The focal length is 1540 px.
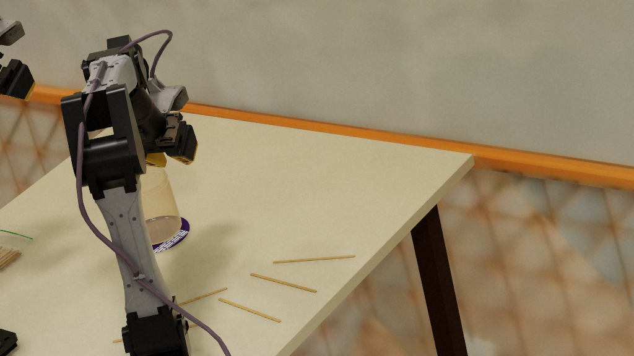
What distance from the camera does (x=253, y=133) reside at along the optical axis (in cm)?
292.5

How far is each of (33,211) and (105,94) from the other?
79.3cm

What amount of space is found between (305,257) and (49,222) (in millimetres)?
550

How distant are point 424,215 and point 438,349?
397 mm

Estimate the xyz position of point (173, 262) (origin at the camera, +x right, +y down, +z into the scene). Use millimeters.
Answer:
(-242, 143, 2584)

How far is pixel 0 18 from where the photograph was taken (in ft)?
8.275

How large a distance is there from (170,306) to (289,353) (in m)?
0.260

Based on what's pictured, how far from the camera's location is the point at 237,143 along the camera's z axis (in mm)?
2906

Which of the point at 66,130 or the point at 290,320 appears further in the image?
the point at 290,320

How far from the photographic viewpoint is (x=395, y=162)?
2714 millimetres

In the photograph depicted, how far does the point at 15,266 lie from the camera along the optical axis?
268.7cm

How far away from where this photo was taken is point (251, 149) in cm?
287.0

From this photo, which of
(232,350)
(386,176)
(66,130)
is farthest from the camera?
(386,176)

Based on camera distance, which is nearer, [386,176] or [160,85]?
[160,85]

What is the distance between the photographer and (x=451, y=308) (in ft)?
9.280

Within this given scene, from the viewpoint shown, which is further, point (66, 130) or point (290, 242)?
point (290, 242)

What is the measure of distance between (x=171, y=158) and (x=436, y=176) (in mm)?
551

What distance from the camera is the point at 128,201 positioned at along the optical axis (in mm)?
2100

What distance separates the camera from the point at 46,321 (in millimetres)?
2512

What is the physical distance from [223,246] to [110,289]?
20.2 centimetres

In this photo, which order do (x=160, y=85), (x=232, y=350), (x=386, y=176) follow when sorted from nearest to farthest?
1. (x=232, y=350)
2. (x=160, y=85)
3. (x=386, y=176)

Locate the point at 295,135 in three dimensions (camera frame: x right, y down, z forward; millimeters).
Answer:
(-40, -80, 2882)

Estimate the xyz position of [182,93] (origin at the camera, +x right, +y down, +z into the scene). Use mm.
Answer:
(-217, -137, 2480)
